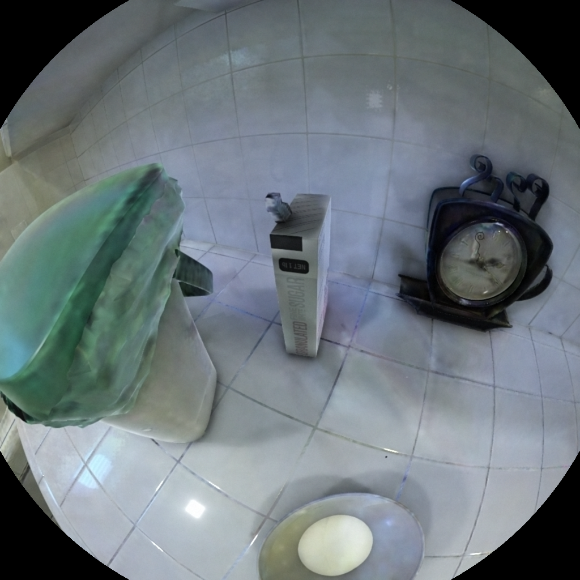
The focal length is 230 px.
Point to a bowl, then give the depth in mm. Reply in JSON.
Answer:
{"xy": [401, 521], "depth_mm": 98}

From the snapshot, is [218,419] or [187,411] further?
[218,419]

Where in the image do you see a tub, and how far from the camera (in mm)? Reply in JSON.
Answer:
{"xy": [65, 359], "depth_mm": 51}

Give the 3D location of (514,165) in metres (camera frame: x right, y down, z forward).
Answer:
(0.267, -0.148, 0.147)

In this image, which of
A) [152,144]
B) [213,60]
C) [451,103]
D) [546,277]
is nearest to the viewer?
[451,103]

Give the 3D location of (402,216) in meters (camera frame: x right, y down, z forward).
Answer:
(0.153, -0.100, 0.274)

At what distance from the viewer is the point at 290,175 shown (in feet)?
1.007

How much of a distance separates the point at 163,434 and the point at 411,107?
0.415 metres

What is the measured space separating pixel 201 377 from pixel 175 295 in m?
0.095

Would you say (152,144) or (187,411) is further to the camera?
(152,144)

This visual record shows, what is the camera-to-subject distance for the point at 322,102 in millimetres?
214

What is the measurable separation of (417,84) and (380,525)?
43.9 cm

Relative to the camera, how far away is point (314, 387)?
24.5 centimetres

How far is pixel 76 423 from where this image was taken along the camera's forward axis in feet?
0.245

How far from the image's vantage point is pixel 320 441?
19.8 centimetres

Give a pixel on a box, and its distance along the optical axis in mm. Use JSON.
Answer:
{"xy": [295, 282], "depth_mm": 194}

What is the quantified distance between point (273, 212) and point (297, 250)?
0.109 ft

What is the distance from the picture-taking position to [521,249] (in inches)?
6.82

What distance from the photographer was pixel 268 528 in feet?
0.427

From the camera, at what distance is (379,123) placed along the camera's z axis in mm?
206

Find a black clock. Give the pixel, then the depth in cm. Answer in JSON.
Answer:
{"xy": [463, 258], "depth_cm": 22.0}
